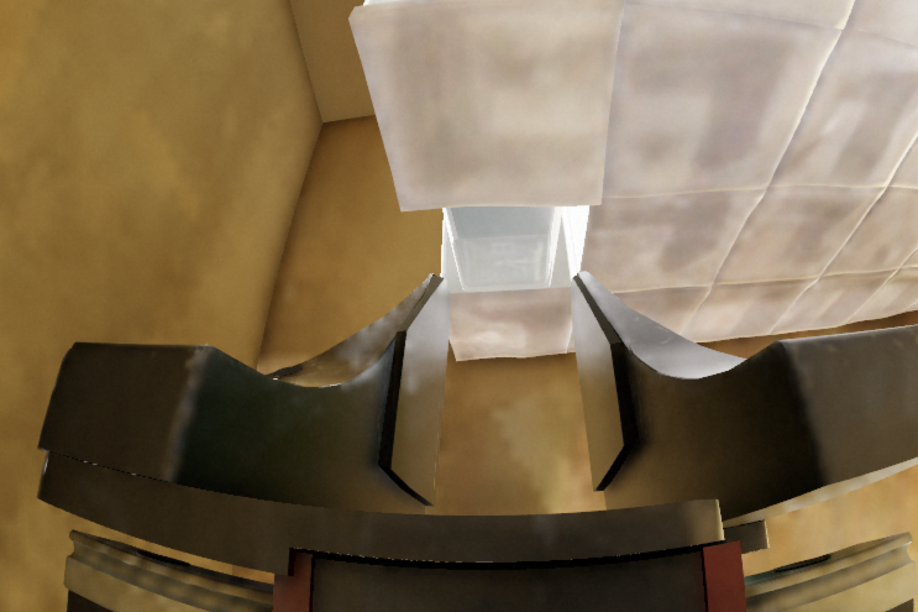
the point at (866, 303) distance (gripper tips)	0.178 metres
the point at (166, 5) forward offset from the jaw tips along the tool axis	0.064 metres
